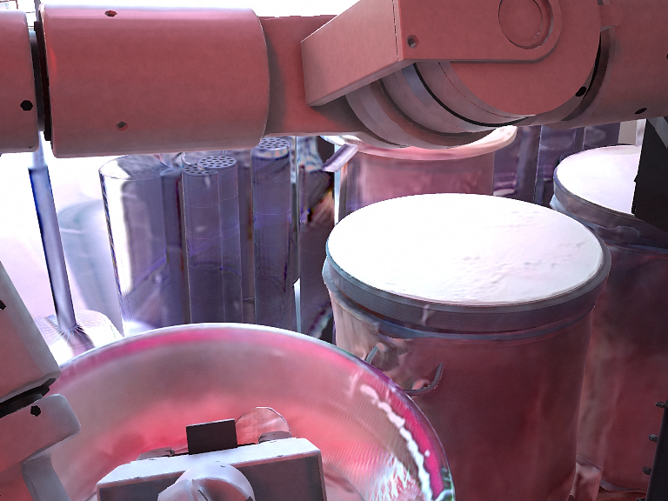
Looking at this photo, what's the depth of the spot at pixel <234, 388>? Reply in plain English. It's about 110.0cm away.
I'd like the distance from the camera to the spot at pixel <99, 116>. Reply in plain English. The spot at pixel <99, 116> sits about 46.3cm away.
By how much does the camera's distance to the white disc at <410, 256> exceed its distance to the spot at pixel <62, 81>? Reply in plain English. Something like 66.4cm.
